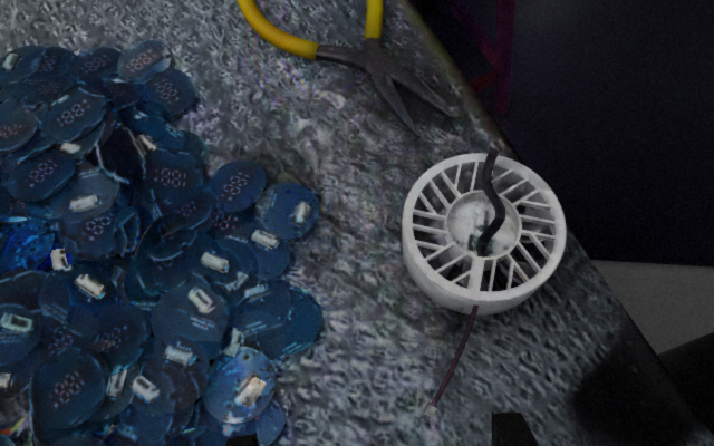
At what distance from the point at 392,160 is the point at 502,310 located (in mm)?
100

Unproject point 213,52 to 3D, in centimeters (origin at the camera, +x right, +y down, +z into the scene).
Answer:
(-8.8, -10.5, 33.8)

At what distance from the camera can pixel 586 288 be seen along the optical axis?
0.27 meters

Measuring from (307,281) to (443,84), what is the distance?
14.0 cm

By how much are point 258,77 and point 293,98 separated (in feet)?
0.09

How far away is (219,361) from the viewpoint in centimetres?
25.3

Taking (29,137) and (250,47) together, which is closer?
(29,137)

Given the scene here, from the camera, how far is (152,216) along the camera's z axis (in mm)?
280

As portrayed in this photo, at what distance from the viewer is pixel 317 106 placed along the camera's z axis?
1.045ft

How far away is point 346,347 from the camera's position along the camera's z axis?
262 millimetres

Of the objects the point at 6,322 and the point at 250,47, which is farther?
the point at 250,47

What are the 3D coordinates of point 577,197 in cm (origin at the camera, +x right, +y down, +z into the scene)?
(44.1, -5.0, 109.9)

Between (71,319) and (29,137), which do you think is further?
(29,137)

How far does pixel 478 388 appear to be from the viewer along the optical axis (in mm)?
252

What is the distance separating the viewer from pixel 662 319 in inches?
28.88

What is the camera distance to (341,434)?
0.807 feet

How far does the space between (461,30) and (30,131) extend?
3.783 feet

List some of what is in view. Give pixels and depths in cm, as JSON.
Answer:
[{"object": "yellow handled pliers", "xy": [385, 65], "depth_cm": 31.7}, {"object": "white fan housing", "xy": [449, 206], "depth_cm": 26.1}]
